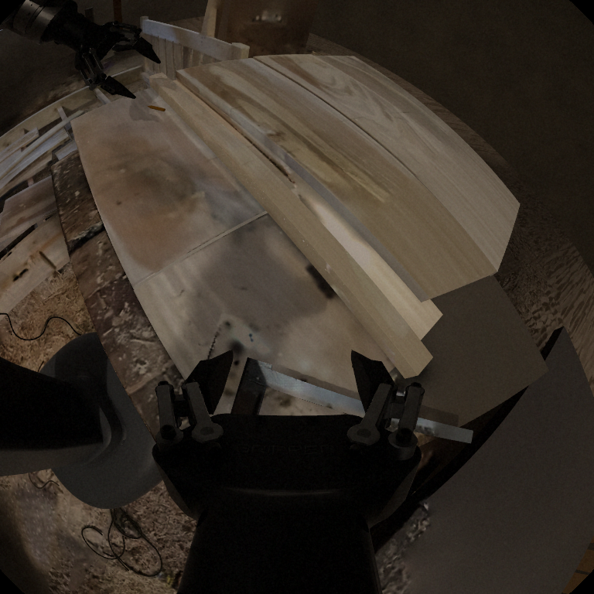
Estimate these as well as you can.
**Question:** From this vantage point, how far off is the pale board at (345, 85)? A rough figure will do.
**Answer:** 23 inches

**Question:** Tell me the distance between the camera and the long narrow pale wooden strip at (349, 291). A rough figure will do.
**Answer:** 13 inches

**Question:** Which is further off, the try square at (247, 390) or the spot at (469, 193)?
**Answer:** the spot at (469, 193)

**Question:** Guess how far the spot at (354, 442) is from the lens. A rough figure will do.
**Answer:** 3 inches

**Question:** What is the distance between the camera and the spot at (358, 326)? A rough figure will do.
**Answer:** 13 inches

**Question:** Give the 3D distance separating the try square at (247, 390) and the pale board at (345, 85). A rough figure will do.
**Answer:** 30 inches

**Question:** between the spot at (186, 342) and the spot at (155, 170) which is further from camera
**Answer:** the spot at (155, 170)

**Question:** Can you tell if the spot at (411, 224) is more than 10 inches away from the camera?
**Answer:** yes

